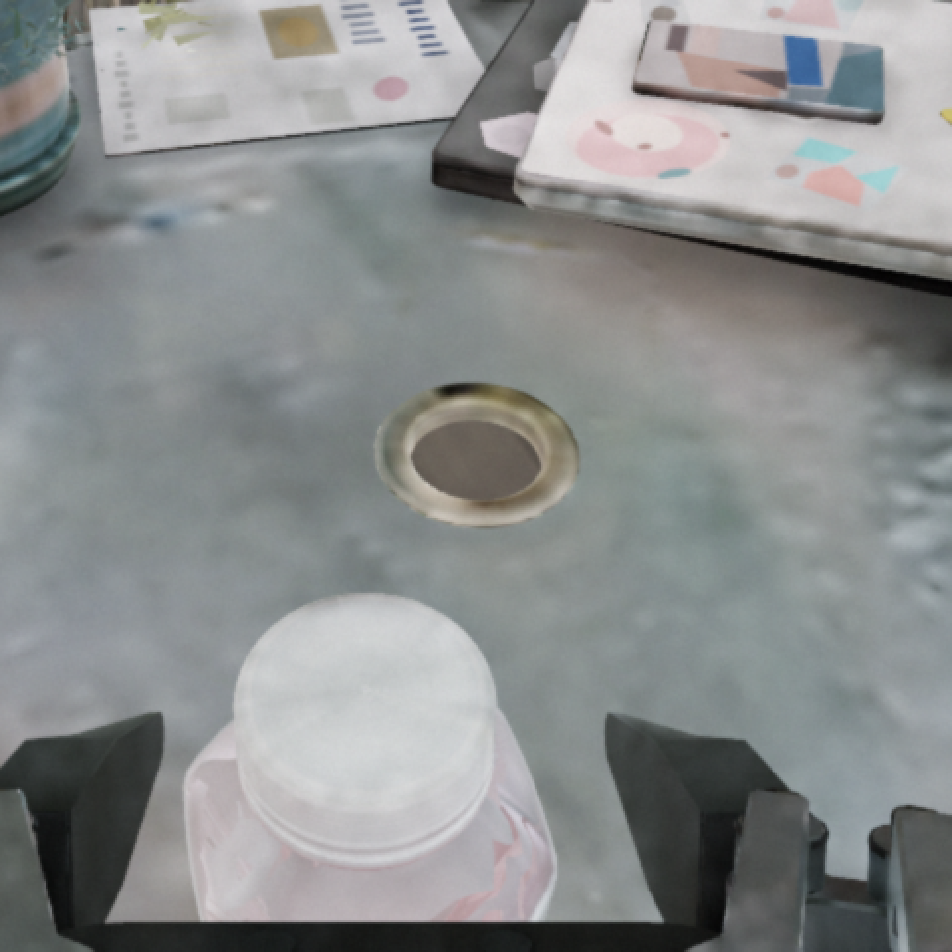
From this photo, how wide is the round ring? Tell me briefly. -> From the image, the width of the round ring is estimated at 7.7 centimeters.
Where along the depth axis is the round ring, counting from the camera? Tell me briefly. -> The range from the camera to the round ring is 46.3 centimeters.
